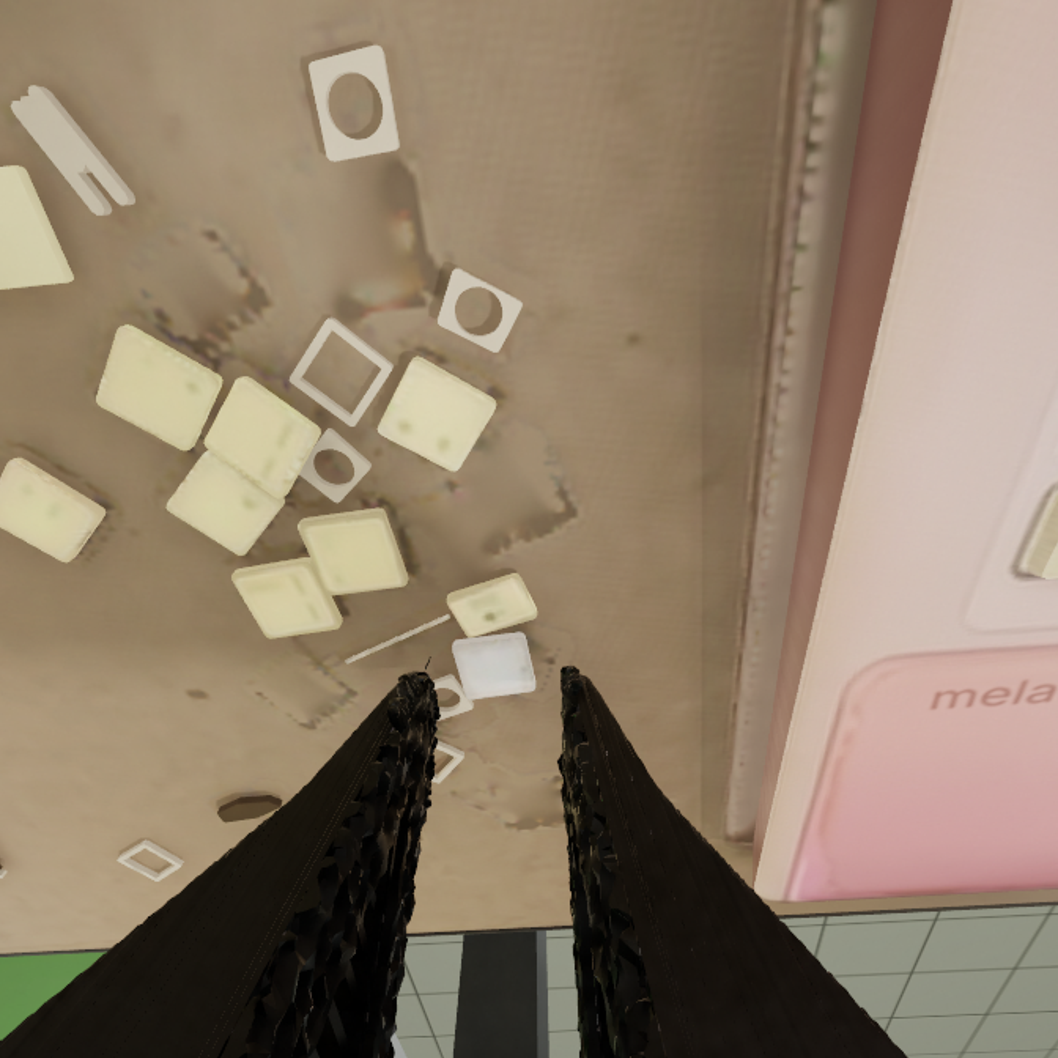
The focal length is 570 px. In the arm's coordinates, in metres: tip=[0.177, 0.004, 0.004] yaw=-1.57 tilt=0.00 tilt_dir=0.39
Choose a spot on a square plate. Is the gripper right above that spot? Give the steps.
Square plate: at (466, 282)
Going straight down, the gripper lands at: (499, 662)
Offset right in the picture ≈ -0.003 m
Offset up in the picture ≈ 0.069 m
Picture right, in the arm's axes = (cos(yaw), sin(yaw)) = (cos(-1.57), sin(-1.57)) = (0.001, -1.000)
Picture up, in the arm's axes = (-sin(yaw), cos(yaw)) = (1.000, 0.001)
Move = offset right · picture right + offset up · picture up = -0.003 · (0.001, -1.000) + 0.069 · (1.000, 0.001) = (0.069, 0.003) m
Target = tip + move = (0.177, 0.004) + (0.069, 0.003) = (0.246, 0.007) m
Distance to move = √(0.069² + 0.003²) = 0.069 m
Lined up (within 0.02 m)? 0.069 ≥ 0.02, so no
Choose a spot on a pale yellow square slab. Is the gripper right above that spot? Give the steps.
Pale yellow square slab: at (2, 247)
Going straight down, the gripper lands at: (499, 662)
Offset right in the picture ≈ -0.065 m
Offset up in the picture ≈ 0.073 m
Picture right, in the arm's axes = (cos(yaw), sin(yaw)) = (cos(-1.57), sin(-1.57)) = (0.001, -1.000)
Picture up, in the arm's axes = (-sin(yaw), cos(yaw)) = (1.000, 0.001)
Move = offset right · picture right + offset up · picture up = -0.065 · (0.001, -1.000) + 0.073 · (1.000, 0.001) = (0.073, 0.065) m
Target = tip + move = (0.177, 0.004) + (0.073, 0.065) = (0.250, 0.069) m
Distance to move = √(0.073² + 0.065²) = 0.098 m
Lined up (within 0.02 m)? 0.098 ≥ 0.02, so no
